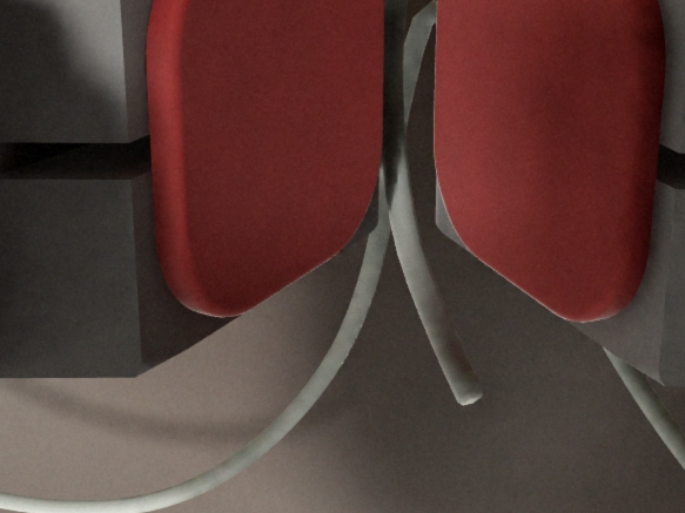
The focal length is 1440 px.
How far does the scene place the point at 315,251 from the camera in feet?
0.403

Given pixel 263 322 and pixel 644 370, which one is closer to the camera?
pixel 644 370

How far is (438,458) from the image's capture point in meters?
0.253

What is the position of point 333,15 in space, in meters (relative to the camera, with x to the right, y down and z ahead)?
(-0.001, -0.020, 0.118)

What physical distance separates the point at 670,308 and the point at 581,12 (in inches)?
0.89

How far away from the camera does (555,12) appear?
10.8 cm

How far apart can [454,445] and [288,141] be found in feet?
0.471

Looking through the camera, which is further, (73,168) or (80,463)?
(80,463)

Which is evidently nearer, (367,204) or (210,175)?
(210,175)

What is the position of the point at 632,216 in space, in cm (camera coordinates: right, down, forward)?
(2.1, -0.3, 10.3)

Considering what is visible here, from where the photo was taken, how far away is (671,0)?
0.323ft

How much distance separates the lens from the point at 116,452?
0.946ft

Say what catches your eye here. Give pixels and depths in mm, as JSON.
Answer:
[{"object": "thin white cord", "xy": [394, 164], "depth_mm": 139}]

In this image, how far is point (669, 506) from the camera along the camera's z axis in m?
0.236

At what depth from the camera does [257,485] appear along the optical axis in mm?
275

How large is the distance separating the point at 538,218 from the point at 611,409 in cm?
12.5

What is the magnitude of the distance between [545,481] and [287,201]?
141mm

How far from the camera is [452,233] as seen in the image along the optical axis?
135 mm
